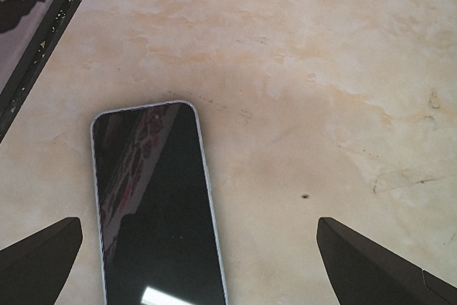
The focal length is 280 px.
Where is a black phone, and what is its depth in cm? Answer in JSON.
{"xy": [181, 290], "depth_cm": 17.2}
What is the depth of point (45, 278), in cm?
8.2
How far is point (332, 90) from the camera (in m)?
0.216
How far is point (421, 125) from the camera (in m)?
0.211
